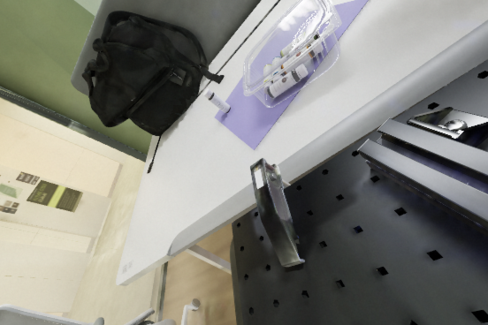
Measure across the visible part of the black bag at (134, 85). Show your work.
Real size ≈ 48.4 cm
Edge pixels: (104, 124), (181, 27)
Apparent size = √((181 - 104)² + (124 - 27)²) = 124 px
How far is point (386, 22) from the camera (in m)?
0.294
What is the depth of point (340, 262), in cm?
15.1
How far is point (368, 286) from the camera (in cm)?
13.3
